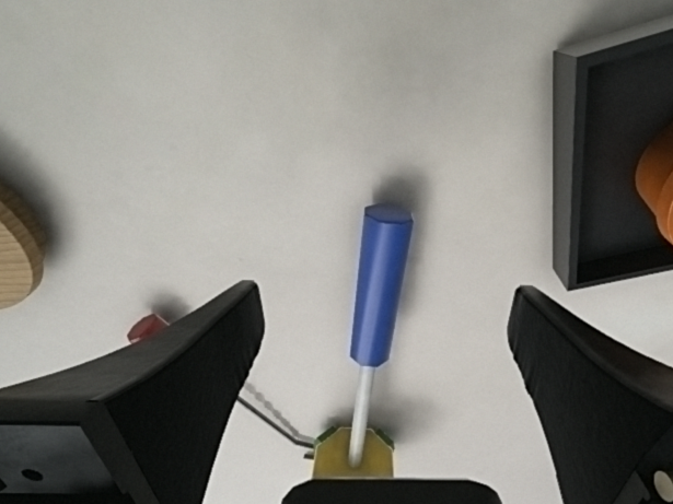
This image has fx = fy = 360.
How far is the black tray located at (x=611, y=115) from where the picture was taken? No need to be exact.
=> 13 centimeters.
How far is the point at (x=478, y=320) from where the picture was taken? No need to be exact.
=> 20 centimeters.
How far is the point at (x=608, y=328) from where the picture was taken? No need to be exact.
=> 19 centimeters.
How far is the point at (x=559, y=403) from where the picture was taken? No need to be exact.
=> 8 centimeters.
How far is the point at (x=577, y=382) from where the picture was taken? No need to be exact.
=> 8 centimeters.
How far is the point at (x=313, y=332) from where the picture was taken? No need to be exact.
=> 22 centimeters.
